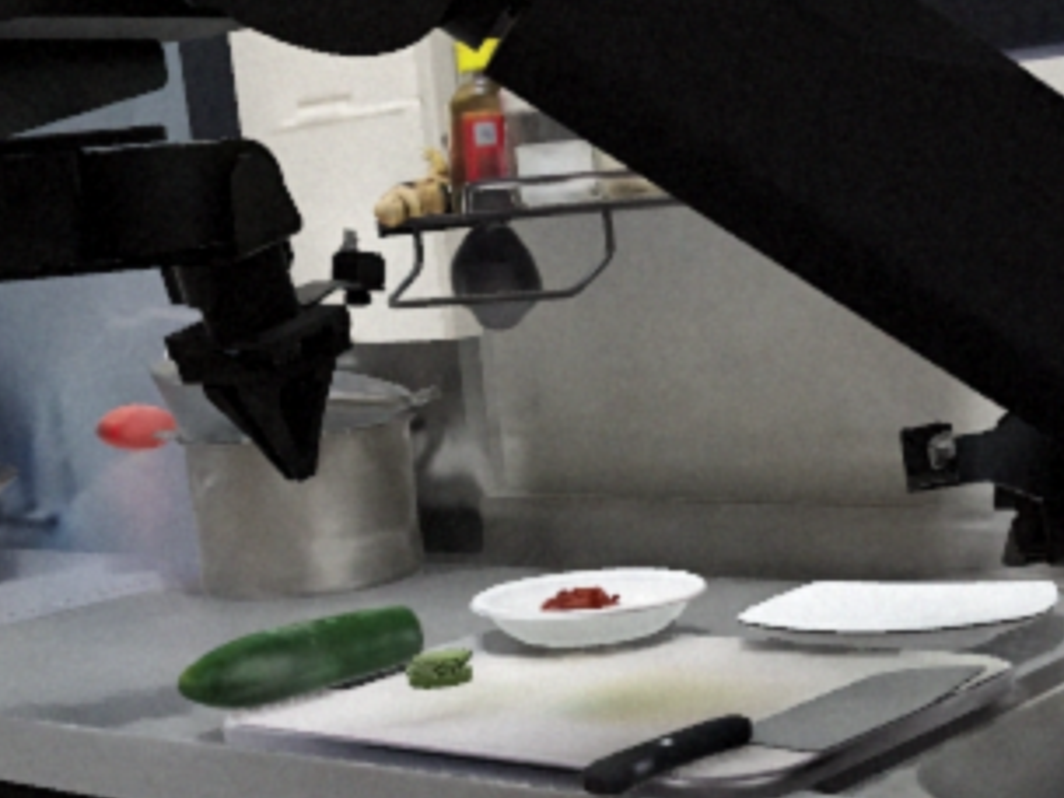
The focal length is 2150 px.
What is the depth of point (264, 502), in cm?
163.3
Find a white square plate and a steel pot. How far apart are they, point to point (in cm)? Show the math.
White square plate: at (932, 614), depth ~ 135.5 cm
Steel pot: at (372, 505), depth ~ 165.9 cm
Difference across the image ~ 40.6 cm
Depth difference = 165.9 - 135.5 = 30.4 cm
Distance = sqrt(difference across the image**2 + depth difference**2) = sqrt(40.6**2 + 30.4**2) = 50.7 cm
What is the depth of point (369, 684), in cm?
126.4
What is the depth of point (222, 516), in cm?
165.1
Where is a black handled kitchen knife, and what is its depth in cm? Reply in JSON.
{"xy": [876, 705], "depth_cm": 109.7}
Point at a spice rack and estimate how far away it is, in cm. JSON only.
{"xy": [509, 288], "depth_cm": 155.8}
